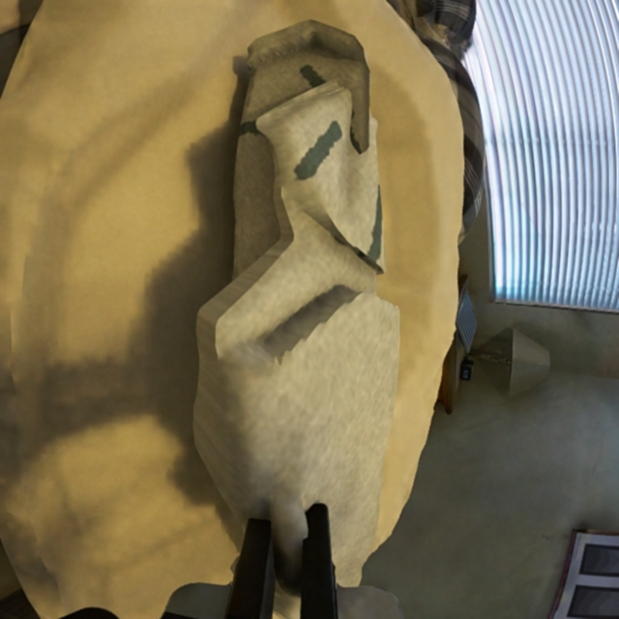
excess range of pixel (x=240, y=244) relative to pixel (x=338, y=363):
0.051 m.
excess range of pixel (x=439, y=48) relative to pixel (x=280, y=319):
0.491 m.
excess range of pixel (x=285, y=217) relative to pixel (x=260, y=407):
0.021 m.
the towel near (x=265, y=372) depth (from camera):
0.070 m.
pixel (x=315, y=358) camera range:
0.077 m.
point-to-point distance pixel (x=315, y=358)–the towel near (x=265, y=372):
0.014 m.
